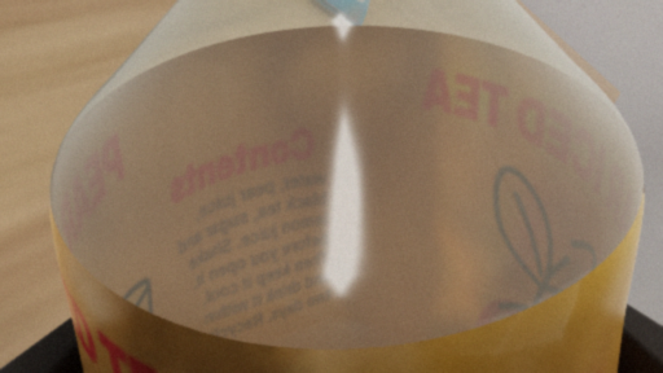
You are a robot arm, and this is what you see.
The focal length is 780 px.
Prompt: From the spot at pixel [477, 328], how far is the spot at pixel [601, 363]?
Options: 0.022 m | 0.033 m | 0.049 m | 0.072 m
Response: 0.022 m

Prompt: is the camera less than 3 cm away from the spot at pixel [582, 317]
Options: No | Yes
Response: No

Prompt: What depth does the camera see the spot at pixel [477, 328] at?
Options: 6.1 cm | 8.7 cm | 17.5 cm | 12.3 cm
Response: 6.1 cm

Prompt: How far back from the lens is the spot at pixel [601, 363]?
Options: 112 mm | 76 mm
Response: 76 mm

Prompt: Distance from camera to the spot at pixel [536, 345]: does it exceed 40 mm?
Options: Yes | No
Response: Yes

